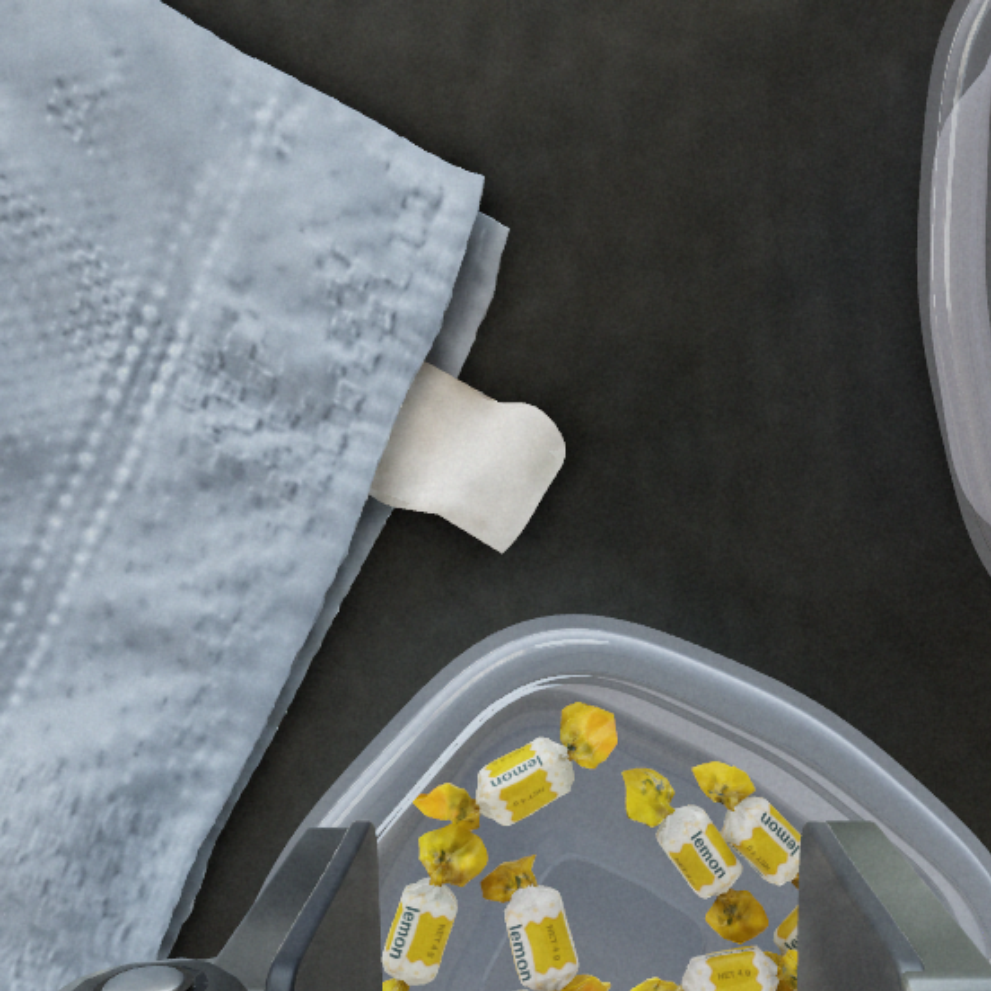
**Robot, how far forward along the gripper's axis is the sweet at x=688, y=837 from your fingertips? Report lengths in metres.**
The sweet at x=688, y=837: 0.177 m.

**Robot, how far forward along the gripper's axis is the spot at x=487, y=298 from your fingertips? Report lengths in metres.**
The spot at x=487, y=298: 0.189 m.

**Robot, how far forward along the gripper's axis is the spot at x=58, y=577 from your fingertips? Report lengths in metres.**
The spot at x=58, y=577: 0.164 m.

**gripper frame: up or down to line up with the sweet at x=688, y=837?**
In the gripper frame, the vertical direction toward the sweet at x=688, y=837 is down.

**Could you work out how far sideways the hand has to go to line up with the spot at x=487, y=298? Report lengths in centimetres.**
2.4 cm left to line up with the spot at x=487, y=298.

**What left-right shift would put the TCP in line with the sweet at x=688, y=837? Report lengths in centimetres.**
2.8 cm right, roughly.

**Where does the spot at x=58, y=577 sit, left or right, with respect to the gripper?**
Hmm, left.

